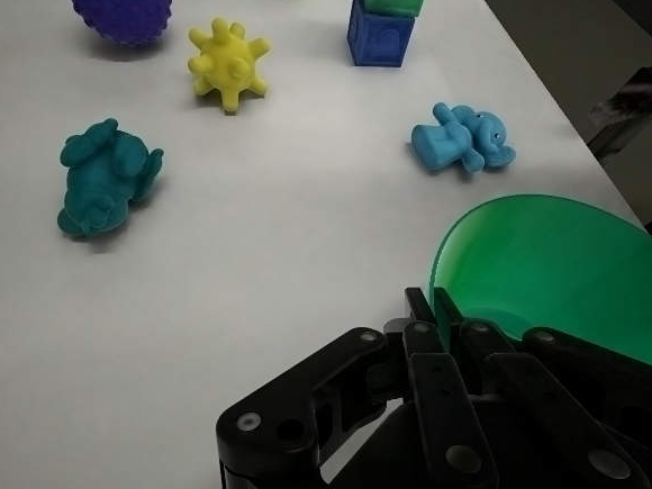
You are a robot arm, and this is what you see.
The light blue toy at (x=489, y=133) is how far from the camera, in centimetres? About 31 centimetres.
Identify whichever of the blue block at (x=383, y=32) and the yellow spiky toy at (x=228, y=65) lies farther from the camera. The blue block.
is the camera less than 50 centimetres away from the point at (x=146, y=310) Yes.
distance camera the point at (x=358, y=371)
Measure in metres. About 0.11 metres.
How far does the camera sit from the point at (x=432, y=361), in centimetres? About 9 centimetres.
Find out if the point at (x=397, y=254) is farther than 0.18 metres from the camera Yes.
